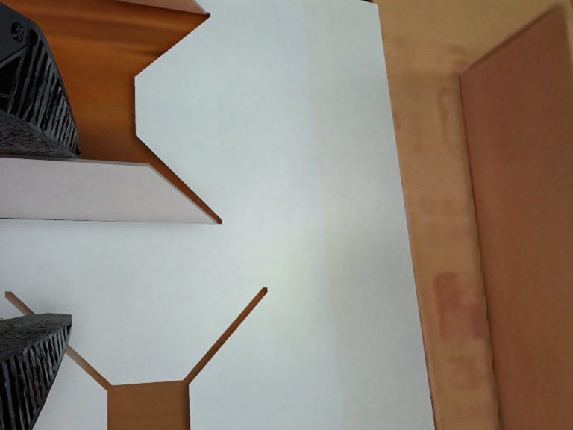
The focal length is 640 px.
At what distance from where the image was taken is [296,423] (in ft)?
0.716

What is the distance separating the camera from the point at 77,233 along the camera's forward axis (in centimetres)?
20.8

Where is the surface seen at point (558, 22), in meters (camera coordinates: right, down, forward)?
(0.104, -0.073, 0.244)

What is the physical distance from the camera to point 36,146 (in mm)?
169

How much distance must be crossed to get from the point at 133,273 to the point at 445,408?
4.91 inches

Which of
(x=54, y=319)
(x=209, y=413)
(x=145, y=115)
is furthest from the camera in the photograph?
(x=145, y=115)

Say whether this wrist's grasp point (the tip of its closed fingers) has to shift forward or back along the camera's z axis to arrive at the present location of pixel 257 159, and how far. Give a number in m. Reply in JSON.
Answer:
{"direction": "forward", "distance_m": 0.041}

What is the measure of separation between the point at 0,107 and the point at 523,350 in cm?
19.7

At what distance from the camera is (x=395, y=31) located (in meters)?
0.280

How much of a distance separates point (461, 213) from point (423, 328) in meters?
0.054

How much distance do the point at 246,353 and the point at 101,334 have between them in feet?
0.160

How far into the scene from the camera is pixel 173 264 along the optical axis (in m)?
0.217

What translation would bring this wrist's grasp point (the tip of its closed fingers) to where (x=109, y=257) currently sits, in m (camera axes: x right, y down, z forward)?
(0.011, 0.007, 0.010)

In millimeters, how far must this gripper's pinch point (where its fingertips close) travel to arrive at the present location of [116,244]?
18

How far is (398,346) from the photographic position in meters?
0.238

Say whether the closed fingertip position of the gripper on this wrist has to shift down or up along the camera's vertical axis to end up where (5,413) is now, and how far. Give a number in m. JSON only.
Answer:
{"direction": "down", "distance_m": 0.039}

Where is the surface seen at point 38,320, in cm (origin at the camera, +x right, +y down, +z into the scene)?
(-7.1, 3.0, 18.2)

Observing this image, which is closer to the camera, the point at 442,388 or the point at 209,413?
the point at 209,413

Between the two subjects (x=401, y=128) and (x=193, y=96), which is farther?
(x=401, y=128)

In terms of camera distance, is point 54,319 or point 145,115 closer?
point 54,319

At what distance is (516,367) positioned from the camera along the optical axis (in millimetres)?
243

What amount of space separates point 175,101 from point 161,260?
60 mm

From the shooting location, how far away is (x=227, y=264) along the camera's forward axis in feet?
0.738

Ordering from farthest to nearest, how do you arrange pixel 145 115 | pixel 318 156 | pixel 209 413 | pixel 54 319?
pixel 318 156 → pixel 145 115 → pixel 209 413 → pixel 54 319

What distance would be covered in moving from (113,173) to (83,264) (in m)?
0.034

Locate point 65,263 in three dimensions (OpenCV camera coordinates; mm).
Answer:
(-71, 15, 204)

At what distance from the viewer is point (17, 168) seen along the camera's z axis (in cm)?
18.2
